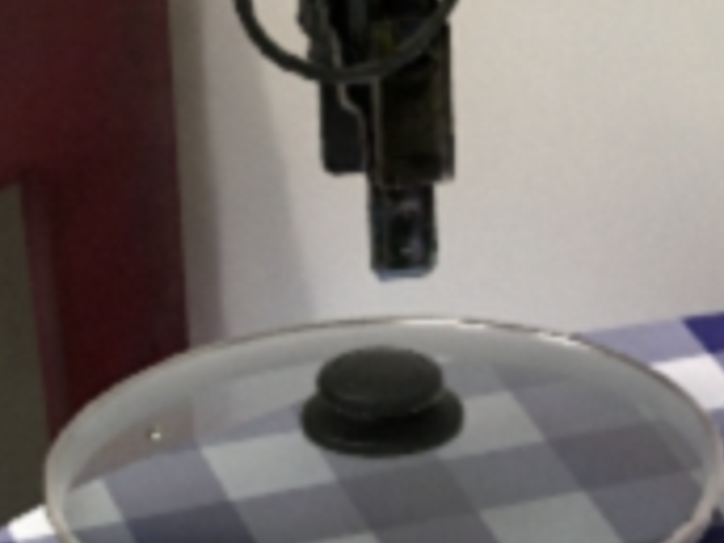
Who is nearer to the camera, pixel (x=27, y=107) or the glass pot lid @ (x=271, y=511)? The glass pot lid @ (x=271, y=511)
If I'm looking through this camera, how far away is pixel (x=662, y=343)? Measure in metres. 1.82m
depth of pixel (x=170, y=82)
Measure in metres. 2.43m
